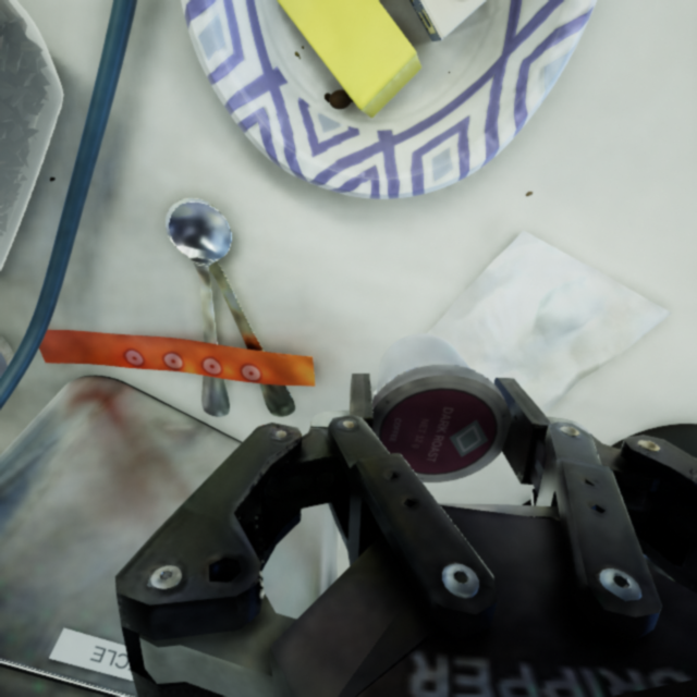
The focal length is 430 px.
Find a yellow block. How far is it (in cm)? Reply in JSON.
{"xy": [367, 65], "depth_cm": 17.9}
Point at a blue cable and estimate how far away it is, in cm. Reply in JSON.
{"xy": [119, 39], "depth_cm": 17.8}
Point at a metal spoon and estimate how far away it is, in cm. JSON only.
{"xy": [193, 228], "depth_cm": 23.7}
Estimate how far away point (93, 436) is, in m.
0.267
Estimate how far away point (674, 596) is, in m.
0.078
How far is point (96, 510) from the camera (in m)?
0.240
